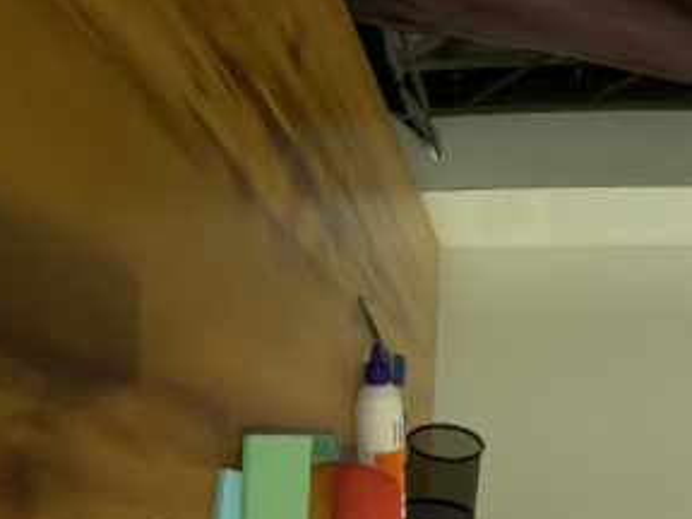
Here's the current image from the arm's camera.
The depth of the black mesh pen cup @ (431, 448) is 71 cm.
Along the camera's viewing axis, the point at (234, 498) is 32 cm out.
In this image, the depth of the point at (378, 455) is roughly 54 cm.
